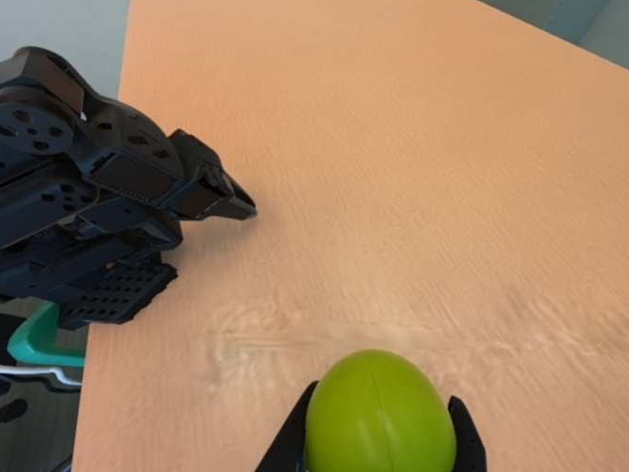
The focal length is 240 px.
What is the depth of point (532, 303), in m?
0.22
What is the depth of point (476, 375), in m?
0.19
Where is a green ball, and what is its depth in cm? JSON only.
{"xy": [369, 439], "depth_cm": 8.0}
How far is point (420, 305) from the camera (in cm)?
21.6
